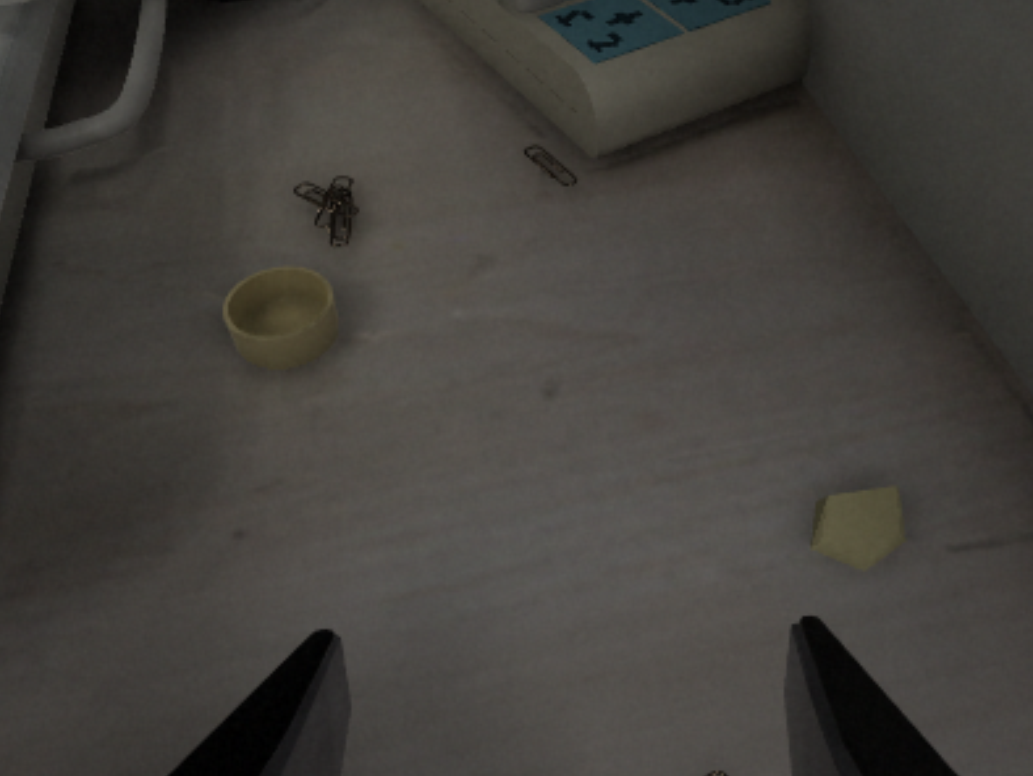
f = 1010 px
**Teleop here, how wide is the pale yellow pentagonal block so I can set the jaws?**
2.3 centimetres

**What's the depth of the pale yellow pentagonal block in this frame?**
24.6 centimetres

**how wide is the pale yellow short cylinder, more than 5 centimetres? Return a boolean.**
false

